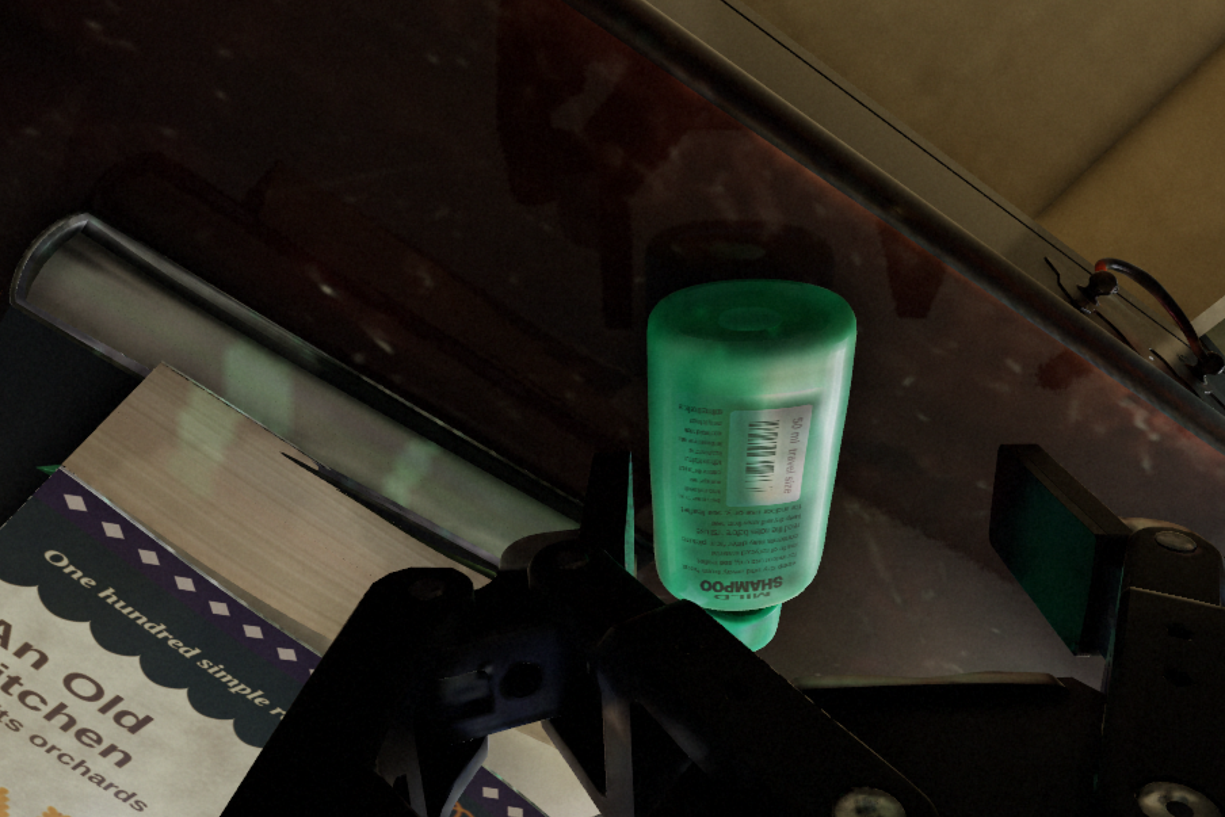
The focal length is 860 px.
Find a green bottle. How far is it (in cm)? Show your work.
Pixel: (752, 431)
Edge pixels: (649, 447), (840, 447)
Size in pixels = 840 - 649 = 191 px
Physical size ~ 3.9 cm
Depth = focal length * physical size / size in pixels = 860 * 3.9 / 191 = 17.6 cm
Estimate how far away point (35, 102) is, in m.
0.143
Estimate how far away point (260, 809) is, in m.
0.077
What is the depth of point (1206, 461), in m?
0.210
